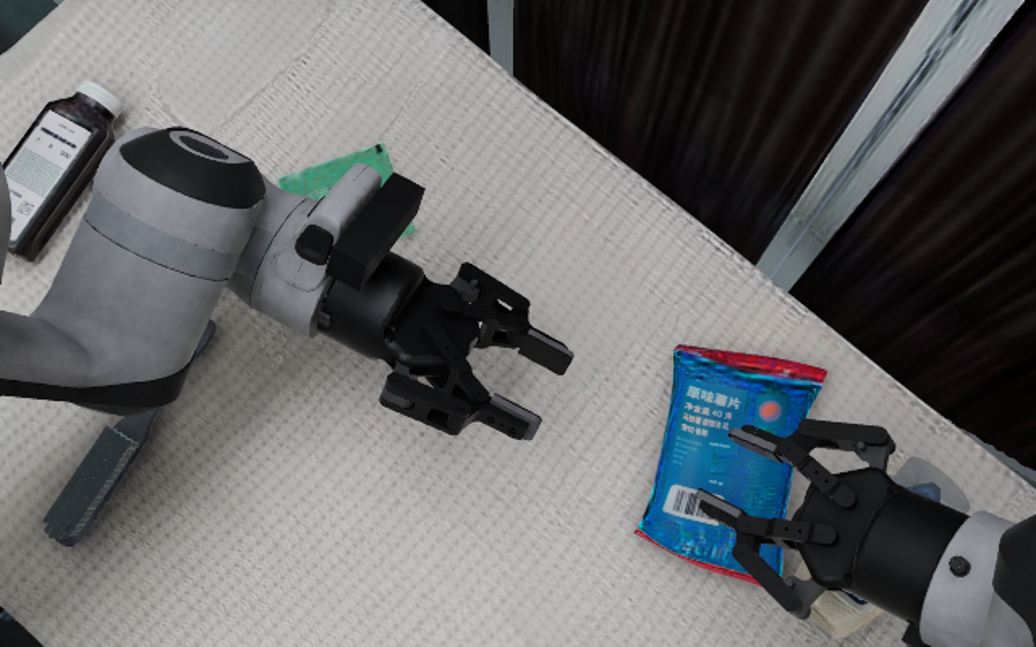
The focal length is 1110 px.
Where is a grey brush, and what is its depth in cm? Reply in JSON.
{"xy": [107, 468], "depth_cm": 86.7}
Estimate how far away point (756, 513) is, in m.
0.86
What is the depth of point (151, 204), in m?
0.65
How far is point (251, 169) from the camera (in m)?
0.71
